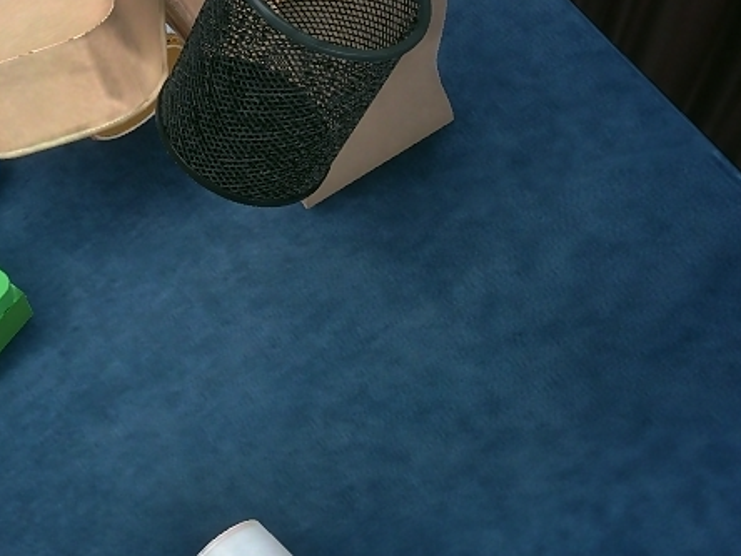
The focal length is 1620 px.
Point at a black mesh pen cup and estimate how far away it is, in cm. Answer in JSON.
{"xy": [224, 161], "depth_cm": 66.9}
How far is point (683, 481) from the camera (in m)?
0.919
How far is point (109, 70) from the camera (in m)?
0.873
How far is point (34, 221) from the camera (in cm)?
97.9
